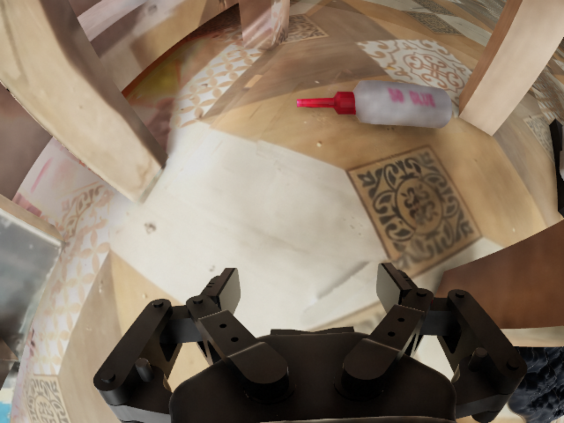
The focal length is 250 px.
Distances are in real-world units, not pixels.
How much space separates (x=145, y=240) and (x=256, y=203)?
0.109 metres

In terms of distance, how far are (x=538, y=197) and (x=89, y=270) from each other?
52.4 cm

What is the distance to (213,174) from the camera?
22.8 cm

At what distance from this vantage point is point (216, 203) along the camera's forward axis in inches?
8.48

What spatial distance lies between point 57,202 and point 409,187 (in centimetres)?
41.5

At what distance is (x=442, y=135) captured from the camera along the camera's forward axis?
0.233 meters

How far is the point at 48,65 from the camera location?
8.1cm

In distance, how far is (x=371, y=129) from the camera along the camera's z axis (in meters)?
0.239

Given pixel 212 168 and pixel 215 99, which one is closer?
pixel 212 168

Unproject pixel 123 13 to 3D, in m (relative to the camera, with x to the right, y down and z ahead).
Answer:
(-0.159, -0.199, 0.157)

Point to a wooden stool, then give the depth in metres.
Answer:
[77, 115], 0.122 metres

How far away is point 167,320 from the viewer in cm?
9.3

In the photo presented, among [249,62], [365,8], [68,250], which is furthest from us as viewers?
[365,8]

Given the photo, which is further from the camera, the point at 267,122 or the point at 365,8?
the point at 365,8

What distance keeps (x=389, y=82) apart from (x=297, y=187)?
14.0 cm

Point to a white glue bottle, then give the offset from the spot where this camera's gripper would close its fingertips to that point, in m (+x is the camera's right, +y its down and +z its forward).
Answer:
(359, 101), offset (0.057, -0.145, 0.062)

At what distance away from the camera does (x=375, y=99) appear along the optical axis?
20.3 cm

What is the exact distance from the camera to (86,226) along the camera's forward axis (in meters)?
0.216

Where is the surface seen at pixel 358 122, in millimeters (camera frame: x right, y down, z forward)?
(81, -95, 244)
